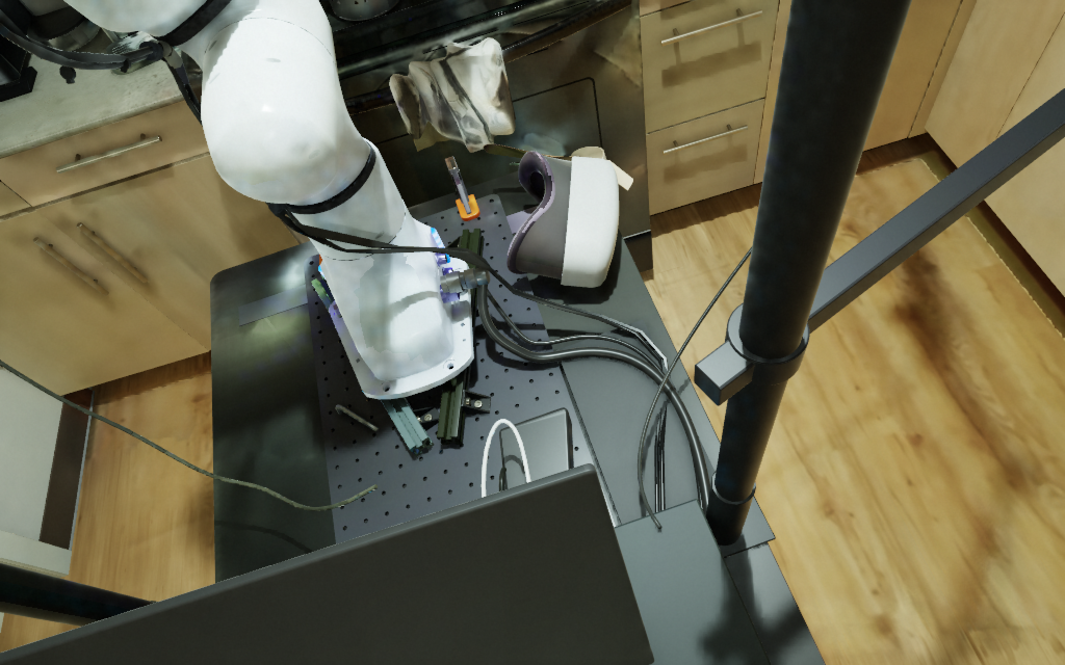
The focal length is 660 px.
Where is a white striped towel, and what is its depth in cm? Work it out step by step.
Position in the image: (447, 92)
Edge pixels: (399, 110), (509, 87)
Apparent size = sqrt((509 - 399)^2 + (110 - 87)^2) = 112 px
Actual size ≈ 17.9 cm
Depth = focal length * actual size / apparent size = 660 * 17.9 / 112 = 105.5 cm
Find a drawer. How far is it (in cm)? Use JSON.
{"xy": [726, 149], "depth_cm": 160.6}
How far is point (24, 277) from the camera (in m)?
1.442
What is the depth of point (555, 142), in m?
1.316
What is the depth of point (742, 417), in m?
0.415
